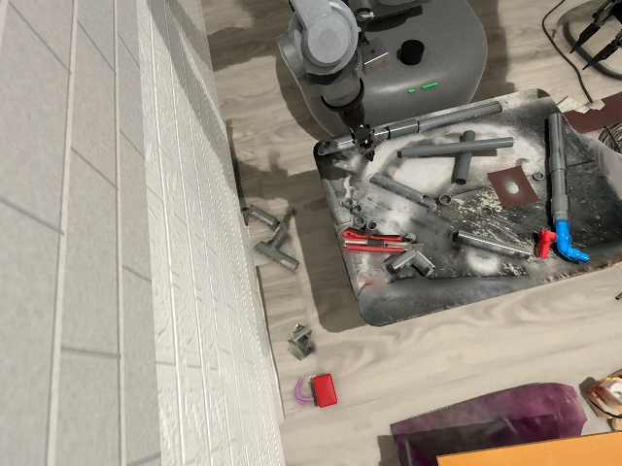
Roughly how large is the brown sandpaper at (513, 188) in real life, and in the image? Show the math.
Real size ≈ 8.9 cm
Edge pixels: (504, 170), (522, 204)
Size in pixels = √((522 − 504)² + (204 − 170)²) = 38 px
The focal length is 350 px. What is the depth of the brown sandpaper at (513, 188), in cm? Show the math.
Distance = focal length × real size ÷ size in pixels = 350 × 8.9 ÷ 38 = 82.0 cm
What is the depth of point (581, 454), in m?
0.587
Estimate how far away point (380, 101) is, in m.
0.943
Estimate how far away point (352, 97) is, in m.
0.558
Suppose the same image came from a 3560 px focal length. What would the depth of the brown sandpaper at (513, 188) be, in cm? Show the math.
Distance = focal length × real size ÷ size in pixels = 3560 × 8.9 ÷ 38 = 833.8 cm
